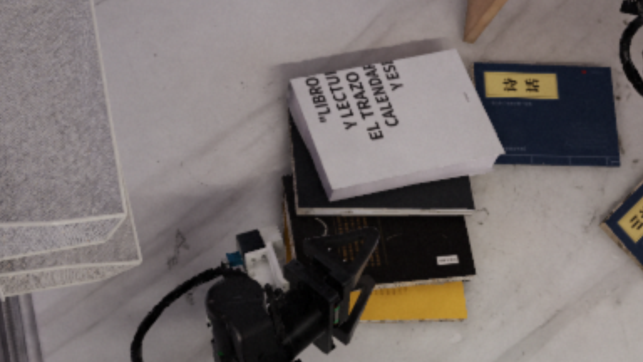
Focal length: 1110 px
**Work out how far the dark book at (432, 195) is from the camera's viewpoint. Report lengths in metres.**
The camera is 1.31 metres from the dark book at (432, 195).

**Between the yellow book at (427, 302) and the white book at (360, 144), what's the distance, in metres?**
Around 0.20 metres, point to point.

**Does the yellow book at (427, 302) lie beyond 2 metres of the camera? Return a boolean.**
false

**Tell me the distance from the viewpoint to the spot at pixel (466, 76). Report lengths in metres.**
Close to 1.36 metres.

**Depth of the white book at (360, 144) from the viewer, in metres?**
It's about 1.29 metres away.

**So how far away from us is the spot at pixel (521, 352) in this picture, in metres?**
The camera is 1.32 metres from the spot at pixel (521, 352).

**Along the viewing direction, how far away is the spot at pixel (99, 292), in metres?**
Somewhere near 1.25 metres.

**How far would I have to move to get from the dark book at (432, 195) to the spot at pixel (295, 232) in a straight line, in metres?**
approx 0.17 metres

